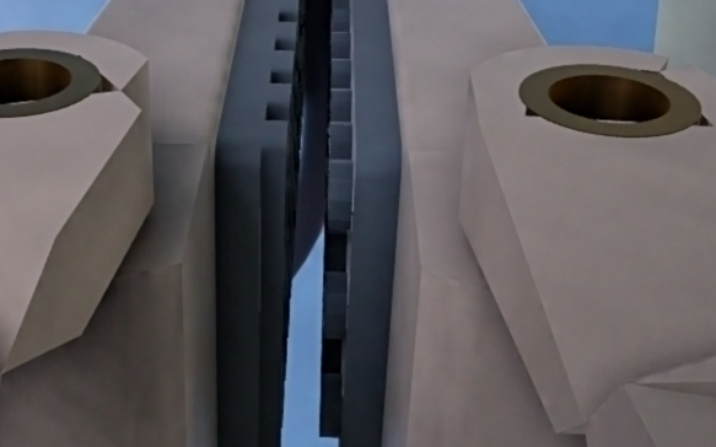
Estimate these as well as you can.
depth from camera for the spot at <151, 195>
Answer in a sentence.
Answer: The camera is 4.1 cm from the spot at <151, 195>.
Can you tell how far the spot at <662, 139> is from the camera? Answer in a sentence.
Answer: Its depth is about 3.9 cm.
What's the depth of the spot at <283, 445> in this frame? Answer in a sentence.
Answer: It's about 16.3 cm away.
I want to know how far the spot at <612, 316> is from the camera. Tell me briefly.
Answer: 3.2 cm.
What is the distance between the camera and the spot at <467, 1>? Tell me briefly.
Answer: 6.5 cm.
